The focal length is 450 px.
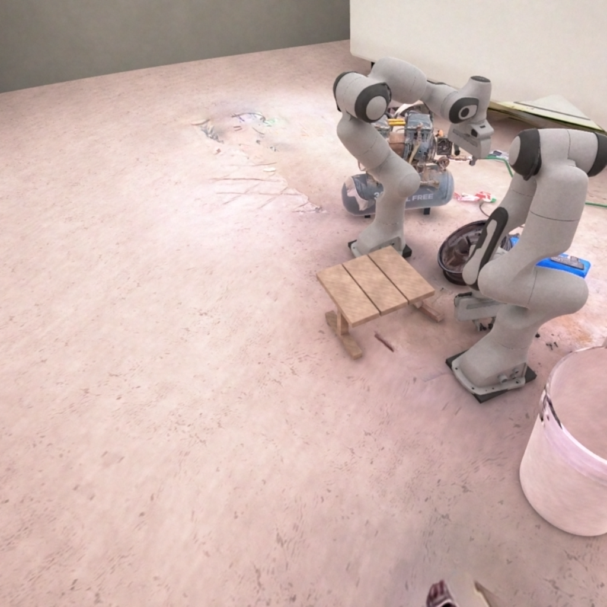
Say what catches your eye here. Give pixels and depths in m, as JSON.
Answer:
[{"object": "wooden stool", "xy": [391, 284], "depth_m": 1.398}]

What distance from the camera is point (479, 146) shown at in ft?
5.18

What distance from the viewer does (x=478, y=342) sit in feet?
4.43

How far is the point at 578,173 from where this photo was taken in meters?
0.98

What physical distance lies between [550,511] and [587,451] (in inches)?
11.72

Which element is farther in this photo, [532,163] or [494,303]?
[494,303]

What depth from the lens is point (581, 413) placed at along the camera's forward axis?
1.13 metres

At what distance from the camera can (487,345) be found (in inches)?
51.66

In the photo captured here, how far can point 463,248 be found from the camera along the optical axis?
1.71m

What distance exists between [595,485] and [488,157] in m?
1.44

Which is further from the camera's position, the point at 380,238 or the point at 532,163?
the point at 380,238

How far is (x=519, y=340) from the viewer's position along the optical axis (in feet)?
4.02

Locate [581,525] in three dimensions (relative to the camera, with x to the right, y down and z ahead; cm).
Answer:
(62.6, 50.1, 100.6)

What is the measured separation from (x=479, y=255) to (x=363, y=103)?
0.55 meters

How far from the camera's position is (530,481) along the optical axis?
3.507 feet

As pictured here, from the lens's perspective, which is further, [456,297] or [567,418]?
[456,297]

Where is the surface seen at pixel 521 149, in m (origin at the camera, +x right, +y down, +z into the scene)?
(0.509, -0.358, 1.040)

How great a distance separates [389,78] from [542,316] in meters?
0.80
